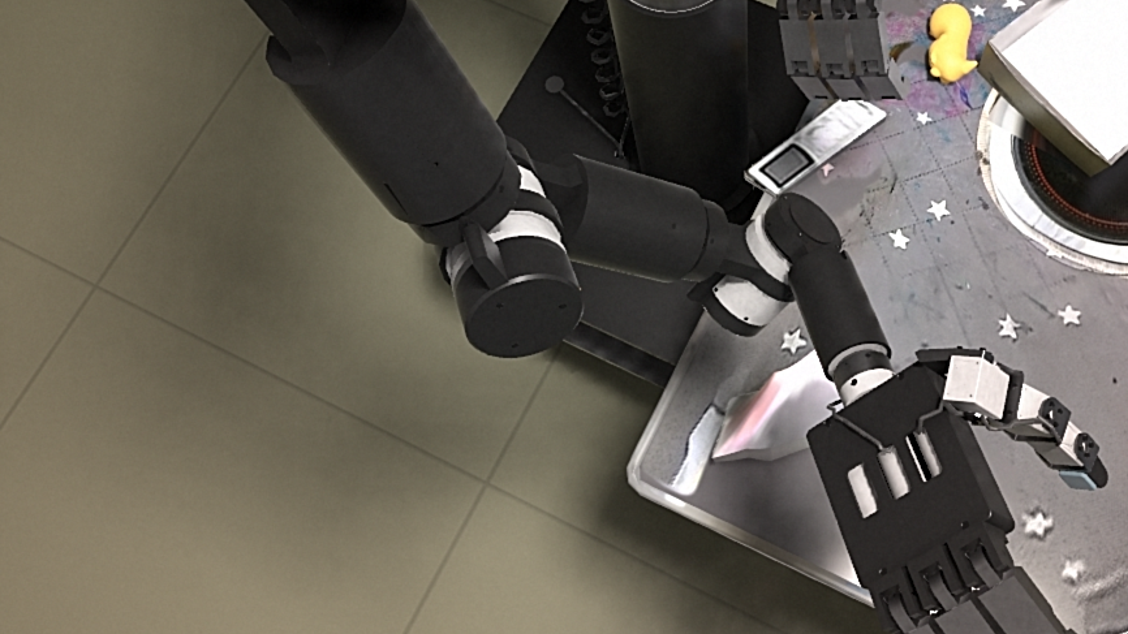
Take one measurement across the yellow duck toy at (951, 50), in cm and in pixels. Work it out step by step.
True size ≈ 9.4 cm
Endpoints: (945, 4), (955, 80)
Apparent size = √((955 - 945)² + (80 - 4)²) = 77 px
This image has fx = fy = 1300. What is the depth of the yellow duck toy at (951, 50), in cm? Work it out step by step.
Distance = focal length × true size / apparent size = 1300 × 9.4 / 77 = 158.7 cm
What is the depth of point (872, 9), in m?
1.12
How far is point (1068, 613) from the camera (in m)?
1.30
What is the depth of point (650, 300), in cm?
180.8
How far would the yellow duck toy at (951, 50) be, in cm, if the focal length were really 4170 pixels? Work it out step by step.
Distance = focal length × true size / apparent size = 4170 × 9.4 / 77 = 509.1 cm
